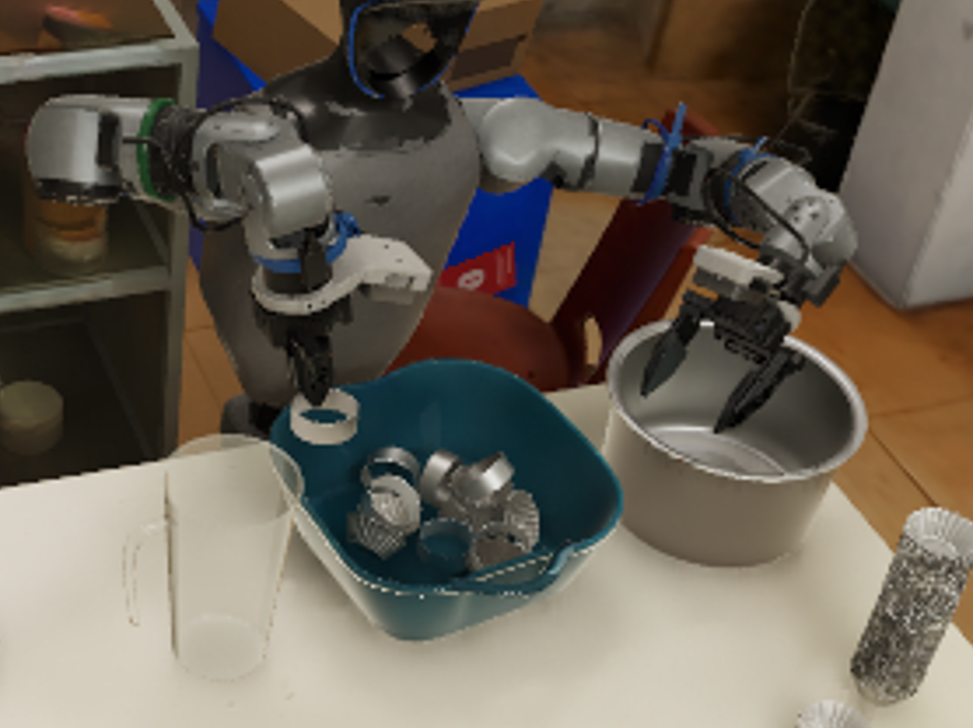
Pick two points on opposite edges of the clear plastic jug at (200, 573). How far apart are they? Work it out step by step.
Real size: about 18.6 cm
Endpoints: (179, 664), (233, 434)
Size in the image = sqrt((233 - 179)^2 + (664 - 434)^2) = 236 px
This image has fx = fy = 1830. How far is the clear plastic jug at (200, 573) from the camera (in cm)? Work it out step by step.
Depth = focal length * real size / size in the image = 1830 * 18.6 / 236 = 144.2 cm
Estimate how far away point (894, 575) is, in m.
1.354
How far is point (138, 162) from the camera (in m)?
1.240
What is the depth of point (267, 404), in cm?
166.2
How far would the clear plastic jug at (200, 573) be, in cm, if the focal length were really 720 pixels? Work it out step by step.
Depth = focal length * real size / size in the image = 720 * 18.6 / 236 = 56.7 cm
